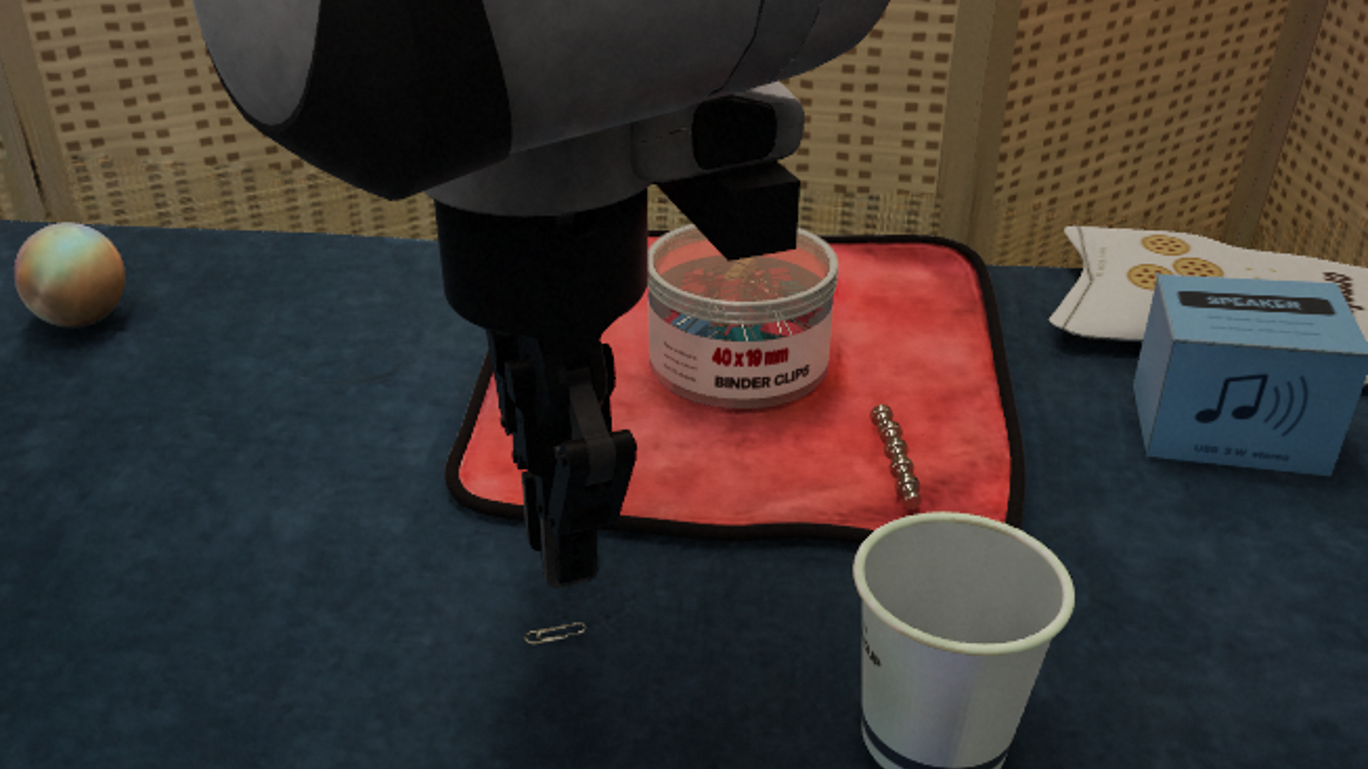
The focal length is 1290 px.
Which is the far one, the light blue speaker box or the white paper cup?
The light blue speaker box, it's more distant.
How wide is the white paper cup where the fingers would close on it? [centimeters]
7 centimetres, roughly.
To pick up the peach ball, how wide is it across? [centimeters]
6 centimetres wide.
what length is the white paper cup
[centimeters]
I make the white paper cup about 10 centimetres.
